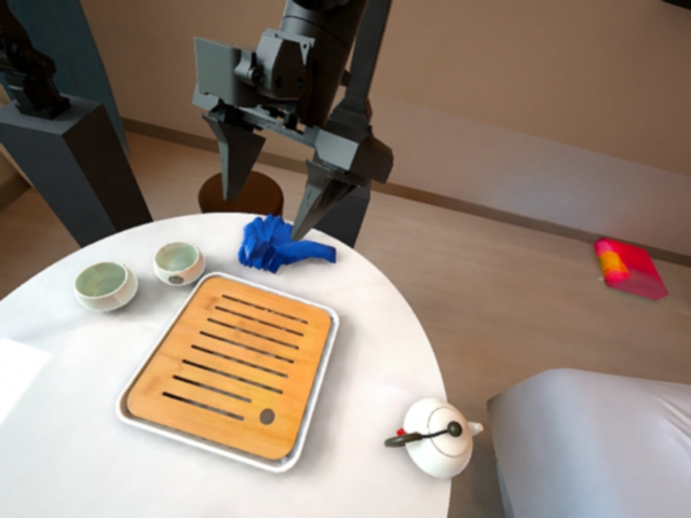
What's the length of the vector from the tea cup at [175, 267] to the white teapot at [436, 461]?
Roughly 43.1 centimetres
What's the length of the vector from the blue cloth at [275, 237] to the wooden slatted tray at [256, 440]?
Roughly 29.6 centimetres
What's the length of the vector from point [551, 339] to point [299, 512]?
Roughly 152.6 centimetres
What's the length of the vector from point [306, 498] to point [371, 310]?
Roughly 25.0 centimetres
